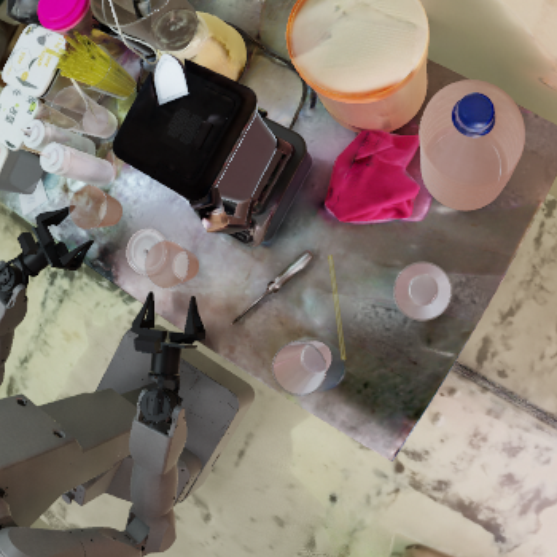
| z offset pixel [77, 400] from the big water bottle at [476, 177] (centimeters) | 74 |
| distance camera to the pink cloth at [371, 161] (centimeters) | 107 |
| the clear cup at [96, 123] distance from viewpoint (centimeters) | 116 |
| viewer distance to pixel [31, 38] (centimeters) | 109 |
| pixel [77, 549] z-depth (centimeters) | 107 |
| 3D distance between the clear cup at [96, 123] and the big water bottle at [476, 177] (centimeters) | 77 |
